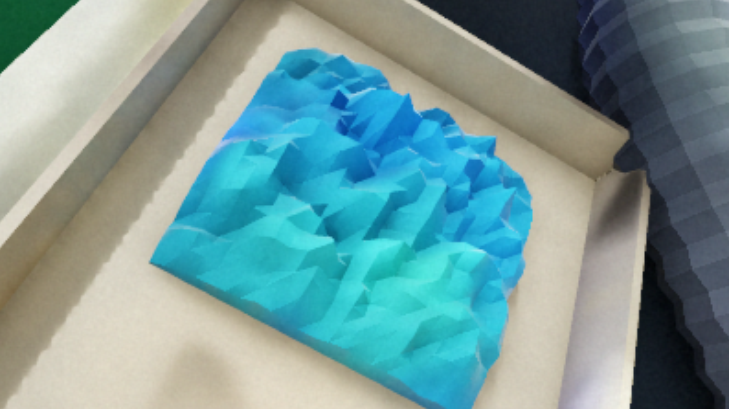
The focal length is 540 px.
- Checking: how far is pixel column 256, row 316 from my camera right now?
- 177 millimeters
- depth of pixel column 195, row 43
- 201 millimeters
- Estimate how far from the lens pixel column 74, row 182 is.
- 157 millimeters
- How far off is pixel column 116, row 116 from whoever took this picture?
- 162 millimeters
